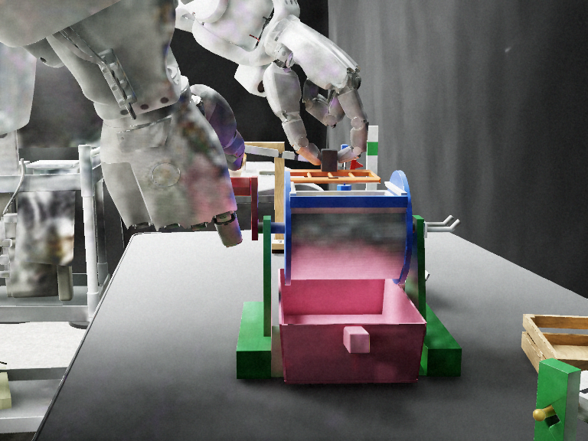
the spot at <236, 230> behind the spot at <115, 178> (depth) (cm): 7.0
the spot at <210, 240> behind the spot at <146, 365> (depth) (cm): 54.5
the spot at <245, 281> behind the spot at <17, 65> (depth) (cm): 34.9
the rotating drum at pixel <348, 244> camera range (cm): 54.4
